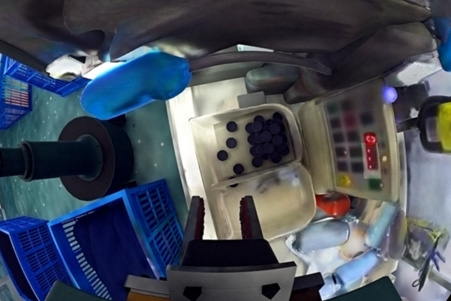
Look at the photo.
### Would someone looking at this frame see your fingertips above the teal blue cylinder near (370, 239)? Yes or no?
Yes

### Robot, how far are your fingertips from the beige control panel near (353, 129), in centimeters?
13.7 cm

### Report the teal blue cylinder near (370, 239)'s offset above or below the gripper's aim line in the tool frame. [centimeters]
Down by 22.0 cm

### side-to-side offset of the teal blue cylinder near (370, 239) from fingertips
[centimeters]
Right by 33.2 cm

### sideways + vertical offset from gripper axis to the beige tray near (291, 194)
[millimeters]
Right by 102 mm, down by 78 mm

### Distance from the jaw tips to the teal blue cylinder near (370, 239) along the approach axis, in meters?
0.079 m

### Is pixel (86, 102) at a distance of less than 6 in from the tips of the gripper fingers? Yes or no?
Yes

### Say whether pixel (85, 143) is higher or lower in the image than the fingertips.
Higher

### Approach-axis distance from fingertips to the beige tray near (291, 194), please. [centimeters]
10.2 cm

